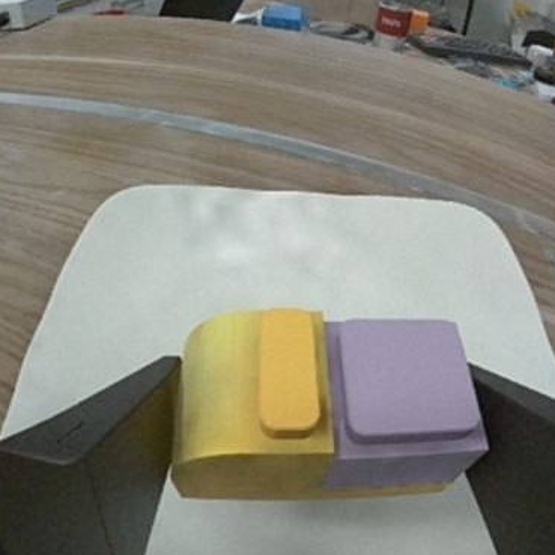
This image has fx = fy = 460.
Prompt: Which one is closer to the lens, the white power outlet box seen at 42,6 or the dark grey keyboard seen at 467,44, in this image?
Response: white power outlet box

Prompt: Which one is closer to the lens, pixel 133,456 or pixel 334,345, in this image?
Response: pixel 133,456

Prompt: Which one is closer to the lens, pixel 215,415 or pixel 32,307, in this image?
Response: pixel 215,415

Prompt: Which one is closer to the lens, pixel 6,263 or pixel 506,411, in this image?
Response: pixel 506,411

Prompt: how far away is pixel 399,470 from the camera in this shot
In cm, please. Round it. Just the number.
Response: 8

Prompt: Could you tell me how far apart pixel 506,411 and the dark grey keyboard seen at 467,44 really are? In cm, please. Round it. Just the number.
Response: 108

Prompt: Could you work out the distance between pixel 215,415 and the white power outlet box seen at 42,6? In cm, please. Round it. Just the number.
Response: 72

